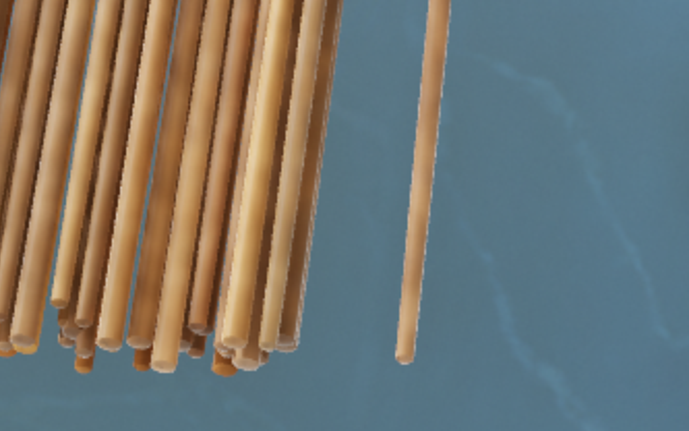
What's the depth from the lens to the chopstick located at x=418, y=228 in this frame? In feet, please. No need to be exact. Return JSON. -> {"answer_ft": 4}
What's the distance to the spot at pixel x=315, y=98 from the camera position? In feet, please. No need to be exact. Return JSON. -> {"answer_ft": 4}
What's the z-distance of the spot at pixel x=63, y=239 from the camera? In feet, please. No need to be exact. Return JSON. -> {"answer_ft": 4}
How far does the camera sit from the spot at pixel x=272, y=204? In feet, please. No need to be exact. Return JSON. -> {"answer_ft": 4}
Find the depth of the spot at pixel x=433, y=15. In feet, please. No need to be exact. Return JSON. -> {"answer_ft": 4}
